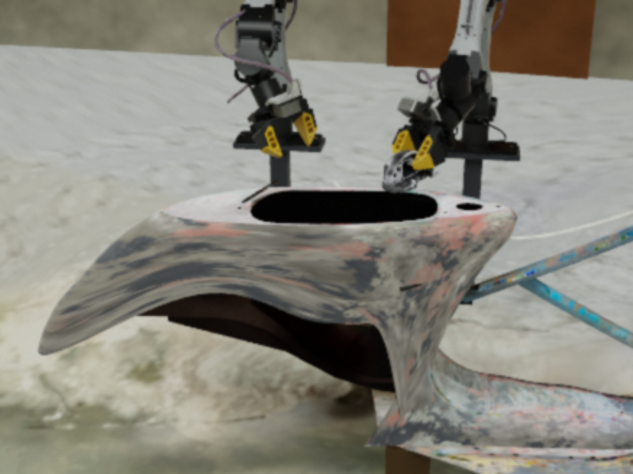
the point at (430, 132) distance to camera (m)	1.93
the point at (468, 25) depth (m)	2.05
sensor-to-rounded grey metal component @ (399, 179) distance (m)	1.91
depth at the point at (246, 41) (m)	1.91
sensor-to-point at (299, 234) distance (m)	1.86
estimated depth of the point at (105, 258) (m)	2.04
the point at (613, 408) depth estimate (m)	2.01
